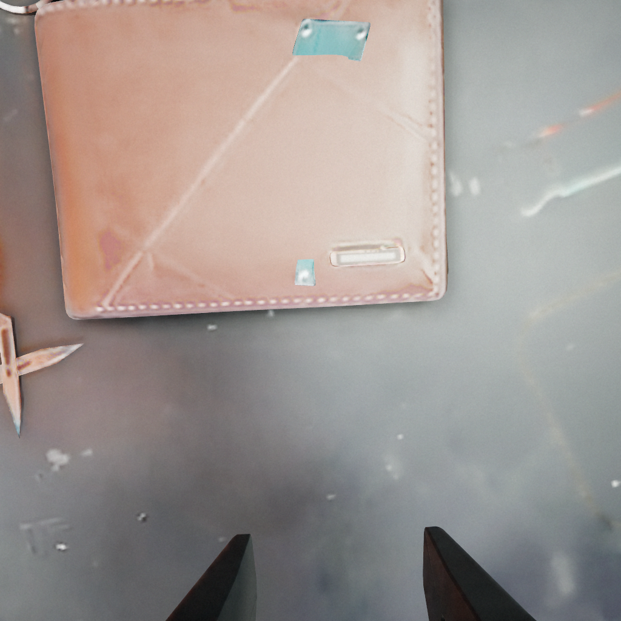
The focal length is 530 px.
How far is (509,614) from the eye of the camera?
68 mm

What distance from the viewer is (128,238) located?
0.160 m

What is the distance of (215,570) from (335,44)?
0.136m

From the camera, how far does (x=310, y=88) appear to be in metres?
0.152

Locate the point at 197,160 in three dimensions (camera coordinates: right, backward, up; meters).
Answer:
(-0.033, -0.156, 0.044)

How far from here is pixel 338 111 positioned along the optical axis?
15.3 centimetres

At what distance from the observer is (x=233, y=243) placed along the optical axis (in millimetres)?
158

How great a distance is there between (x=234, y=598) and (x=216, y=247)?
10.1 centimetres

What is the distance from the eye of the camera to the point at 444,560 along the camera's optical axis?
0.084m

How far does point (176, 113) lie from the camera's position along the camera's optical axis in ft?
0.509

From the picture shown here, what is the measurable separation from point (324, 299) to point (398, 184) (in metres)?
0.040

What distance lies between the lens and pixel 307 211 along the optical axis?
0.156 metres

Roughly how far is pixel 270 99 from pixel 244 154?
17mm

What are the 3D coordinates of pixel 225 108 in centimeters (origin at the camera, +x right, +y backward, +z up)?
(-2.5, -15.4, 5.9)
